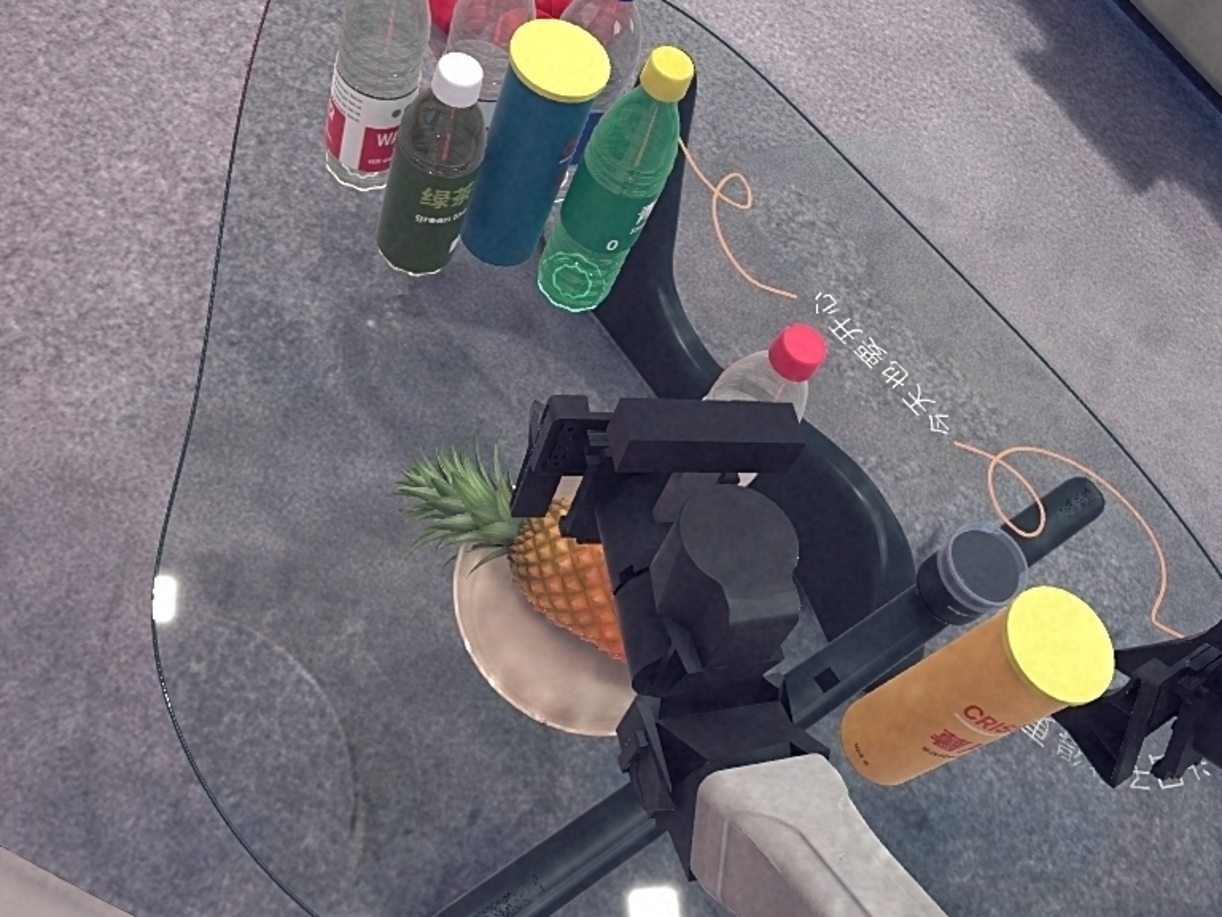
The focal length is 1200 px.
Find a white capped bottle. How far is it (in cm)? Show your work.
Location: (427, 164)
Edges: (388, 172), (472, 196)
Size in pixels = √((472 - 388)² + (196 - 172)²) = 87 px
Physical size ≈ 6.2 cm
Depth = focal length · physical size / size in pixels = 1200 · 6.2 / 87 = 85.5 cm
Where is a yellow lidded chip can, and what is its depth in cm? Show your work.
Location: (957, 718)
Edges: (915, 664), (968, 751)
Size in pixels = √((968 - 915)² + (751 - 664)²) = 102 px
Physical size ≈ 6.4 cm
Depth = focal length · physical size / size in pixels = 1200 · 6.4 / 102 = 75.3 cm
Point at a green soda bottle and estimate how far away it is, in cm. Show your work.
Location: (587, 234)
Edges: (571, 182), (647, 218)
Size in pixels = √((647 - 571)² + (218 - 182)²) = 84 px
Physical size ≈ 6.2 cm
Depth = focal length · physical size / size in pixels = 1200 · 6.2 / 84 = 88.6 cm
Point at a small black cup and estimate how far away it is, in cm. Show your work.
Location: (993, 575)
Edges: (930, 613), (1013, 539)
Size in pixels = √((1013 - 930)² + (613 - 539)²) = 111 px
Physical size ≈ 8.5 cm
Depth = focal length · physical size / size in pixels = 1200 · 8.5 / 111 = 91.9 cm
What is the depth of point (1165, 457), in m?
1.638
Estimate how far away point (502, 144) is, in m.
0.866
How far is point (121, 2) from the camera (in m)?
1.463
